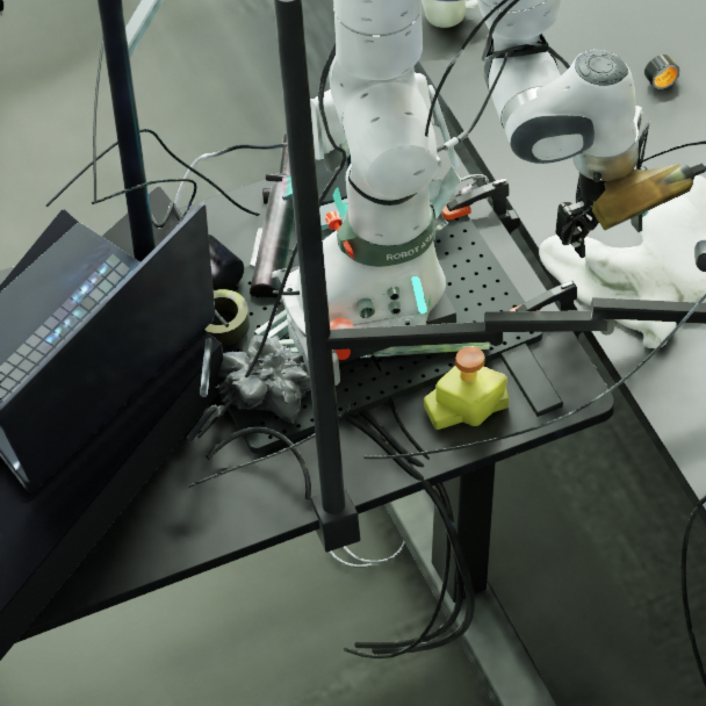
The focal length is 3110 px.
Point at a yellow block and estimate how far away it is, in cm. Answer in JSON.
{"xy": [469, 400], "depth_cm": 416.5}
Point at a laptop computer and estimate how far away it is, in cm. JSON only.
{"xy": [87, 296], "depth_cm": 425.1}
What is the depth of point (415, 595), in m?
4.983
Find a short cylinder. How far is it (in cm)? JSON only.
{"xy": [665, 80], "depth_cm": 469.2}
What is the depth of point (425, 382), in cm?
425.2
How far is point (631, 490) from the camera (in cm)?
510.0
